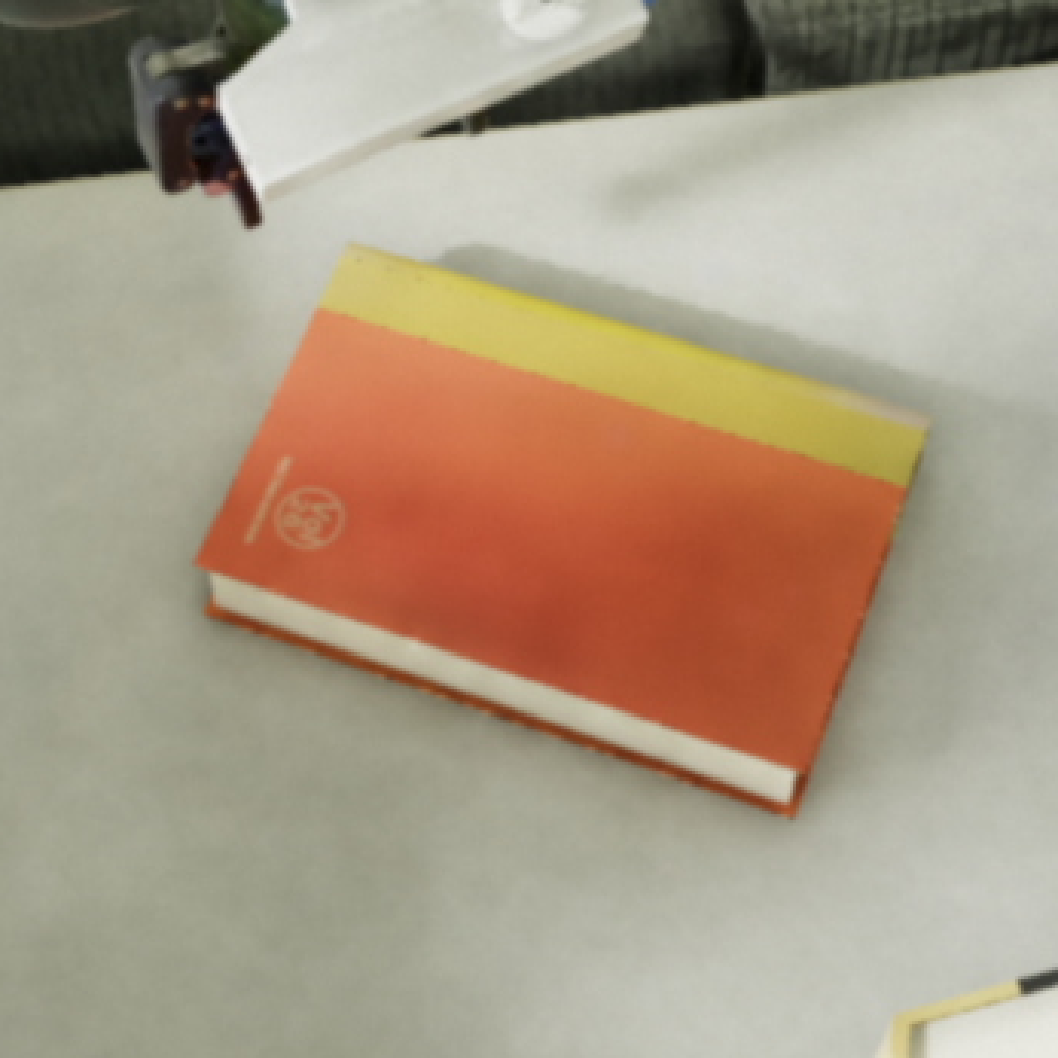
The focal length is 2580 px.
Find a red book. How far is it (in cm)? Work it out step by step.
Location: (480, 455)
Edge pixels: (267, 411), (864, 618)
Size in pixels = √((864 − 267)² + (618 − 411)²) = 632 px
Real size ≈ 24.2 cm
Depth = focal length × real size / size in pixels = 2580 × 24.2 / 632 = 98.8 cm
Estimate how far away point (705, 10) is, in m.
1.221
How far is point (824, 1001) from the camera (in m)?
0.926
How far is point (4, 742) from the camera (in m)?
1.009
